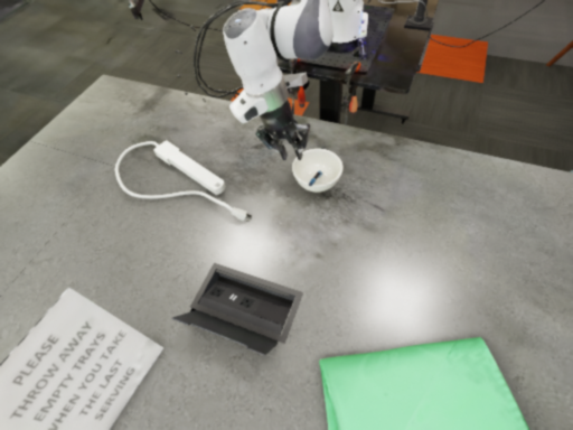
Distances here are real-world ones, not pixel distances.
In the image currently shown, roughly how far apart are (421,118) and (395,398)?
227.3cm

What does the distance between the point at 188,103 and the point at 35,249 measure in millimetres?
636

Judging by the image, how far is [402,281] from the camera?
2.490 ft

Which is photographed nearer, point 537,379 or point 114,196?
point 537,379

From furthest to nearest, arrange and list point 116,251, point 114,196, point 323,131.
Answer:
1. point 323,131
2. point 114,196
3. point 116,251

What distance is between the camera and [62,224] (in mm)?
910

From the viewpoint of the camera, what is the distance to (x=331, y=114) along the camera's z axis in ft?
4.552

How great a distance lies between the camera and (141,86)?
1244 mm

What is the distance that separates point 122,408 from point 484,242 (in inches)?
33.42

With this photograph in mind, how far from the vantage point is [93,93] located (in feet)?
4.067

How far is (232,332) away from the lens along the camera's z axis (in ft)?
2.240

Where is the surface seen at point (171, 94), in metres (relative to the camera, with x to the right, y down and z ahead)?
(-0.407, -0.426, 1.205)

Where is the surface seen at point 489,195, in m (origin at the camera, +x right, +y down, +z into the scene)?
(0.523, -0.050, 0.875)

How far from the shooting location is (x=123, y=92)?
123.2 cm

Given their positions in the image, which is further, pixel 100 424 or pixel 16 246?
pixel 16 246

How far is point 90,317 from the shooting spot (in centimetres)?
56.3

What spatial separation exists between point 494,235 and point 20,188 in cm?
129.1
